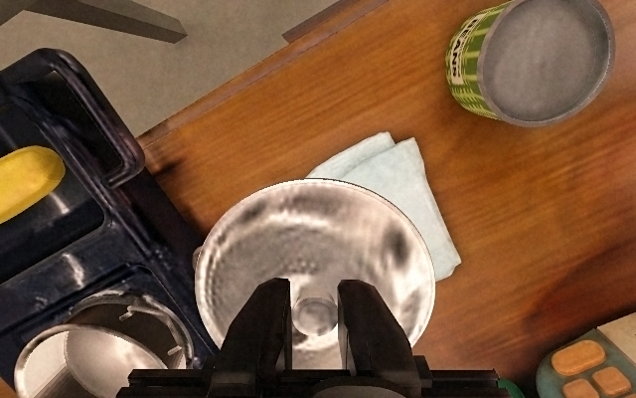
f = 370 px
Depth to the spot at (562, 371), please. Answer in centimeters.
About 26.6 centimeters.
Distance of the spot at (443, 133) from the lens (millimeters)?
Approximately 243 millimeters.
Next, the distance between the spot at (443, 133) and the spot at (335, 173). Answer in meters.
Estimated: 0.075 meters.
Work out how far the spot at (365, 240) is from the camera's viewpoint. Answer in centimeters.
It's roughly 13.6 centimeters from the lens.
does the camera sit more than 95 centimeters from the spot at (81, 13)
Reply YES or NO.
NO
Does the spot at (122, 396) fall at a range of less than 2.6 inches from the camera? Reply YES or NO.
NO
